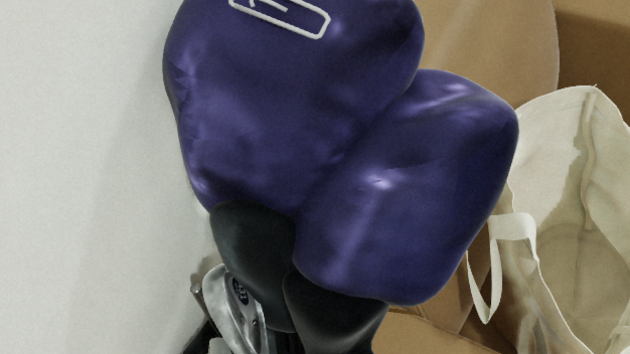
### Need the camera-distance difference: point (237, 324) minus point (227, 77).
Around 6.5 centimeters.

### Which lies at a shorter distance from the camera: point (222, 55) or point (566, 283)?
Point (222, 55).

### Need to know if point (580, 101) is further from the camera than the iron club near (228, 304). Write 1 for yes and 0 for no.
1

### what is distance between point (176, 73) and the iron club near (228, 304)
Around 17.1 centimeters.

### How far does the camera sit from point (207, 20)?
Around 36.3 centimeters.

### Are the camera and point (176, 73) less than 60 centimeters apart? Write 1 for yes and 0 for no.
1

